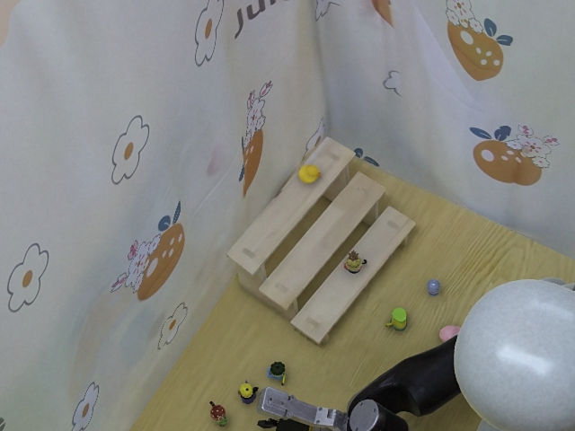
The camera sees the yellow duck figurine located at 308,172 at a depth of 2.2 meters.
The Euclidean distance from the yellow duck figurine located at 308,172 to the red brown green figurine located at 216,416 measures 0.5 meters.
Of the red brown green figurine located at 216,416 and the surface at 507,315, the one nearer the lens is the surface at 507,315.
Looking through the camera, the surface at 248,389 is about 2.2 meters away.
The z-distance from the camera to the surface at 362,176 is 2.3 meters.
